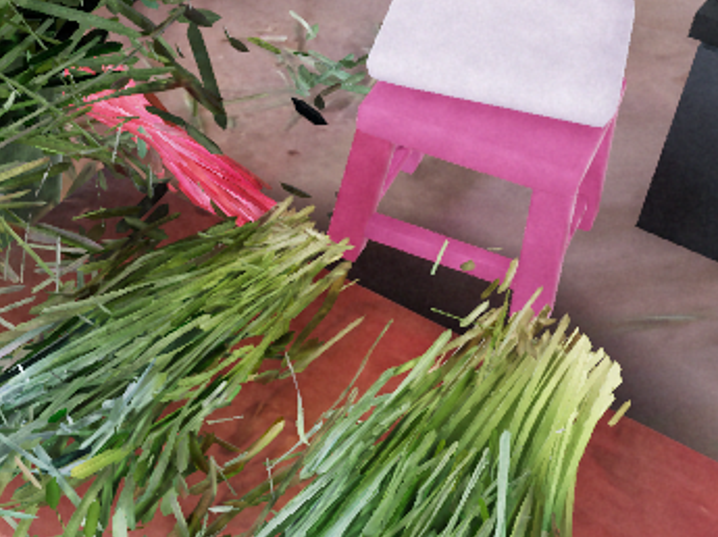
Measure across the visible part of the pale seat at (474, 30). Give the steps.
Physical size ≈ 24.5 cm
Opposite edges: (387, 12), (625, 63)
Size in the image = sqrt((625 - 387)^2 + (63 - 12)^2) = 243 px
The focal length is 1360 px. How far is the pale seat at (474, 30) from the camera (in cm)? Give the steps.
Distance = focal length * physical size / size in the image = 1360 * 24.5 / 243 = 137.1 cm
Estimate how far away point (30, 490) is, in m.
0.882
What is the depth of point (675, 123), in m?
1.431
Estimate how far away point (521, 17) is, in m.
1.398
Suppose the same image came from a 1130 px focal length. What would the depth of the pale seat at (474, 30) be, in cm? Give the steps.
Distance = focal length * physical size / size in the image = 1130 * 24.5 / 243 = 113.9 cm
